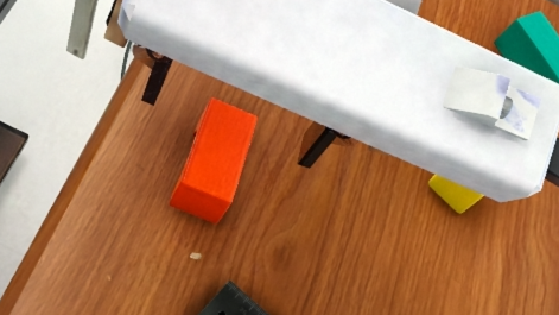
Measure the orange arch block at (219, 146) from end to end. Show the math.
True size ≈ 6.5 cm
Opposite edges: (195, 216), (234, 107)
Size in pixels = √((234 - 195)² + (216 - 107)²) = 116 px
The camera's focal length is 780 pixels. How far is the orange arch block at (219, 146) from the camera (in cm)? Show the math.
Distance from the camera = focal length · true size / size in pixels = 780 · 6.5 / 116 = 43.7 cm
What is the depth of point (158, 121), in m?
0.45
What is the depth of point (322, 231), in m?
0.46
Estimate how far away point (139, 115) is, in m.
0.45
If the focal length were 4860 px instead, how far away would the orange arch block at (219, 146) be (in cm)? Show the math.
Distance from the camera = focal length · true size / size in pixels = 4860 · 6.5 / 116 = 272.3 cm
